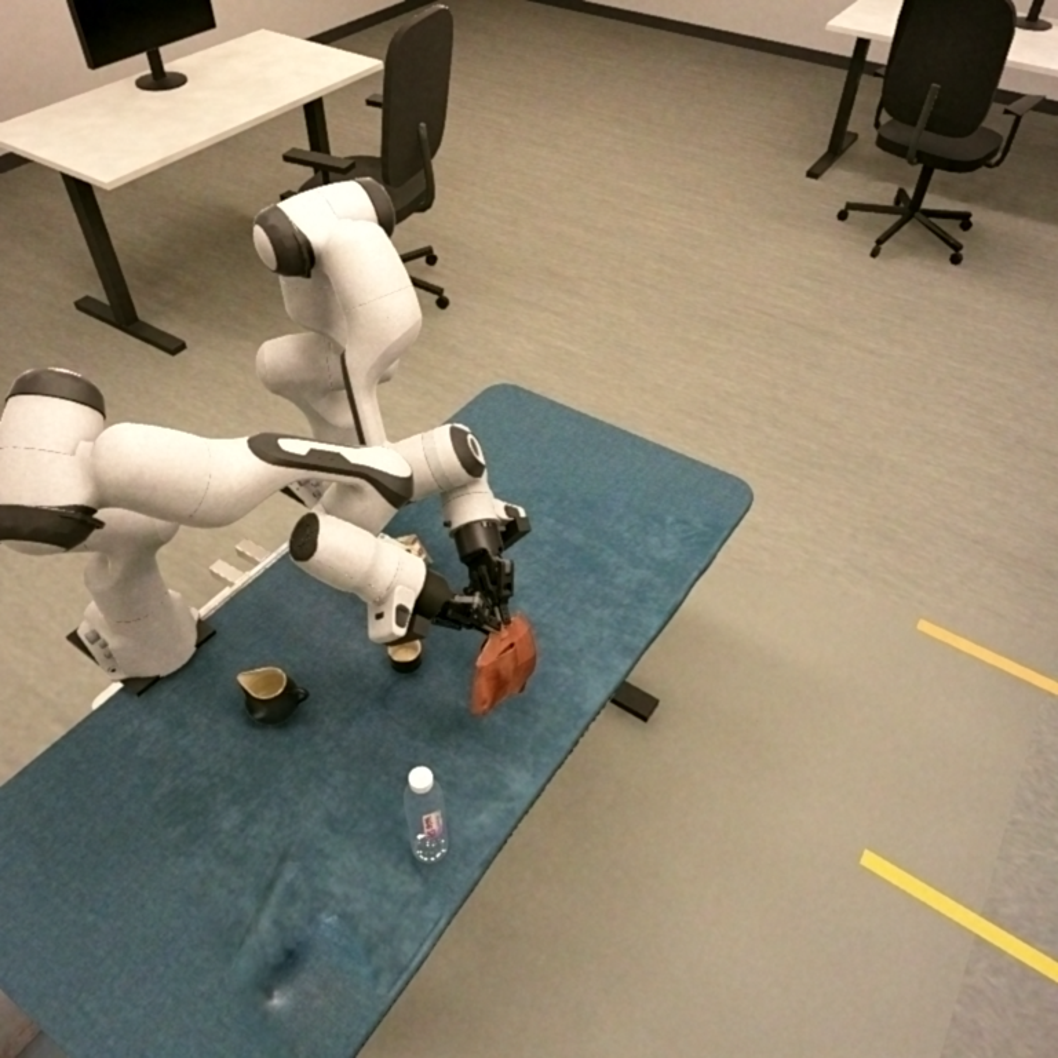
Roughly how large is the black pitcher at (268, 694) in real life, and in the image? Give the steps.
Physical span ≈ 10.7 cm
Edge pixels: (244, 672), (291, 715)
Span in pixels = √((291 − 244)² + (715 − 672)²) = 64 px
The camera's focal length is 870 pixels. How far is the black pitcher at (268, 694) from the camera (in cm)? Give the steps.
Depth = focal length × physical span ÷ span in pixels = 870 × 10.7 ÷ 64 = 145.5 cm
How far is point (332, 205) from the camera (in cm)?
127.7
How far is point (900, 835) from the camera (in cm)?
212.4
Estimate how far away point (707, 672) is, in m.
2.444
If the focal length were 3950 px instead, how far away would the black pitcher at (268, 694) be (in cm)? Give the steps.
Depth = focal length × physical span ÷ span in pixels = 3950 × 10.7 ÷ 64 = 660.4 cm
